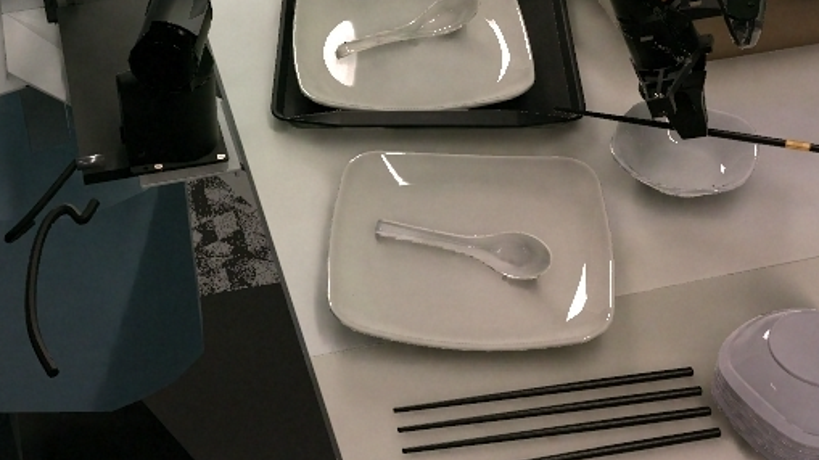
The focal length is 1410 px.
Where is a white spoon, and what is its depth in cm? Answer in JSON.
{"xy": [520, 264], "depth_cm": 119.5}
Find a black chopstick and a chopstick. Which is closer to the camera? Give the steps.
Black chopstick: at (784, 143), depth ≈ 123.0 cm
Chopstick: at (615, 402), depth ≈ 108.2 cm
Depths: 108.2 < 123.0
Closer: chopstick
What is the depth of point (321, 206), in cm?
129.1
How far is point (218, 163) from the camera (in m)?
1.337
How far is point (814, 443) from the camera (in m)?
0.999
